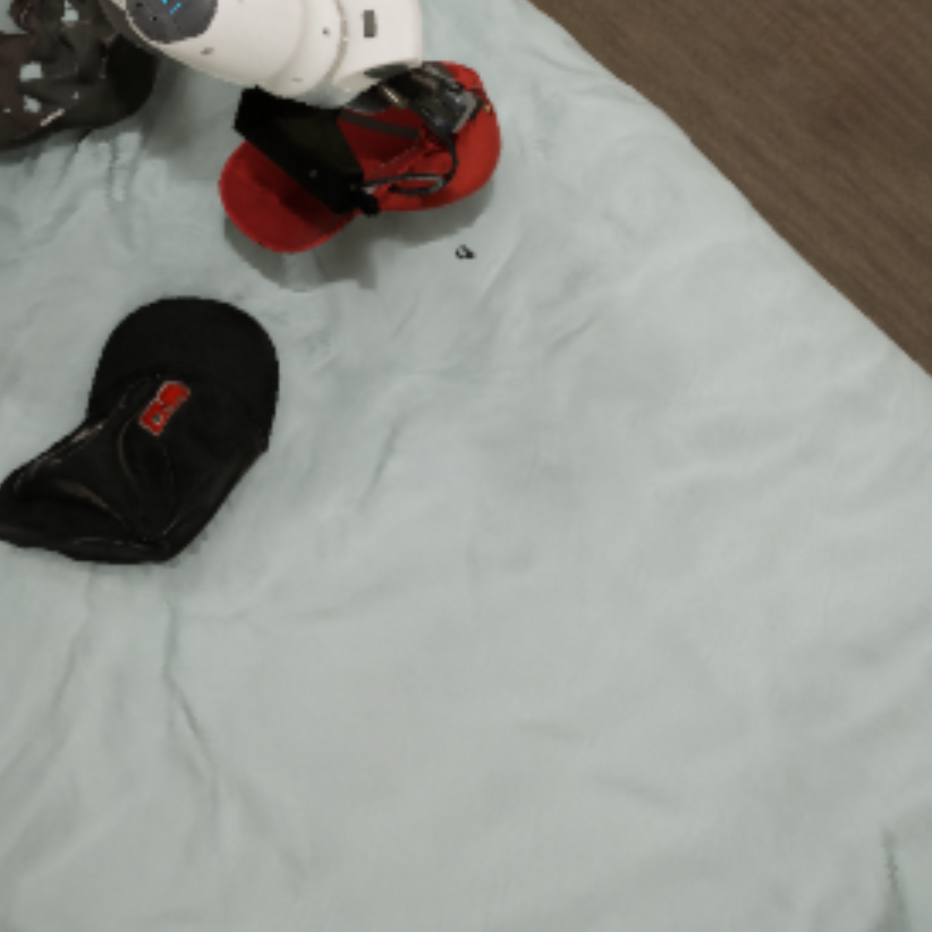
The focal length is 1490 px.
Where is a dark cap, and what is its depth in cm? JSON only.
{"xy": [154, 447], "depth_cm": 128.4}
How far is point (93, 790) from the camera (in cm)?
123.1
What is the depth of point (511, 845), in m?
1.264
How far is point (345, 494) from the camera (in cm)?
132.5
